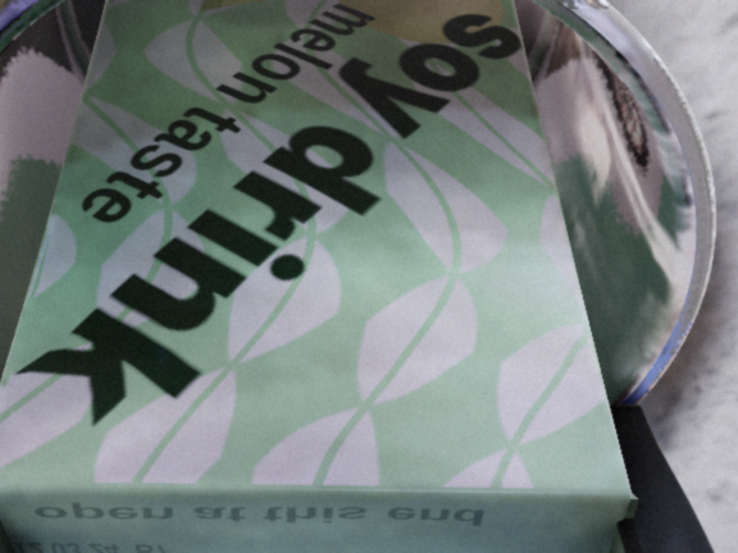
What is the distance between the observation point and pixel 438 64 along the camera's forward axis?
0.486 feet

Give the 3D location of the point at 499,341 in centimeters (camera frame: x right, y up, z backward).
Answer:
(1.3, -0.7, -11.3)

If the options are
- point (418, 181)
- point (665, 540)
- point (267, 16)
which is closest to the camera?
point (665, 540)

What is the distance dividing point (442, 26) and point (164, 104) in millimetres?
43

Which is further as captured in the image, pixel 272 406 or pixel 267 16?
pixel 267 16

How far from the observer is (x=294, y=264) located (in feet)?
0.39

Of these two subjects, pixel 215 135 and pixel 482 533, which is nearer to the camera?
pixel 482 533

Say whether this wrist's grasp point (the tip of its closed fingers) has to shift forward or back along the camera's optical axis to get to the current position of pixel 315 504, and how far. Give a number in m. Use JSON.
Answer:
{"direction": "back", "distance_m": 0.031}

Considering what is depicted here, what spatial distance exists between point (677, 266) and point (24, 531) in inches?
3.24

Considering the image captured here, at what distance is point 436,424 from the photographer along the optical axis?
0.345 feet

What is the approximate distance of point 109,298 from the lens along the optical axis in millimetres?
114

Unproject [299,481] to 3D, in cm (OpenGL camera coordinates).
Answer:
(-0.6, -1.9, -10.0)

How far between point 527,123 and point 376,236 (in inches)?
1.26

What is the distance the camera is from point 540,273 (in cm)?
12.1

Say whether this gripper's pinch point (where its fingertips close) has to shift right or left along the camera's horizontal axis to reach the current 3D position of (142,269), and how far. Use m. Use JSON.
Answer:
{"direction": "left", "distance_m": 0.018}

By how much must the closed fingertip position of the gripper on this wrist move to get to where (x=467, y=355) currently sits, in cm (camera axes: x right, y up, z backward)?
(1.6, 1.4, 2.1)

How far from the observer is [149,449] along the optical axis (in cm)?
10.2

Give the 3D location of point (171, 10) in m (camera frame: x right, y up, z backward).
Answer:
(-0.028, 0.038, -0.157)

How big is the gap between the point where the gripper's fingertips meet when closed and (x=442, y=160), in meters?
0.04

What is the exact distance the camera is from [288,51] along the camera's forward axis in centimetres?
14.7

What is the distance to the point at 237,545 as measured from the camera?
0.10 metres

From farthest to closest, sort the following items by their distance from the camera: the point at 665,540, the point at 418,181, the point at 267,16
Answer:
1. the point at 267,16
2. the point at 418,181
3. the point at 665,540

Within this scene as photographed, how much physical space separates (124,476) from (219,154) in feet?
0.15

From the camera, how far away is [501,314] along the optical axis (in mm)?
116

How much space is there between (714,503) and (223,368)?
226 mm

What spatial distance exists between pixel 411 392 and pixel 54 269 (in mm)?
42

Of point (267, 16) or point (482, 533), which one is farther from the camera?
point (267, 16)
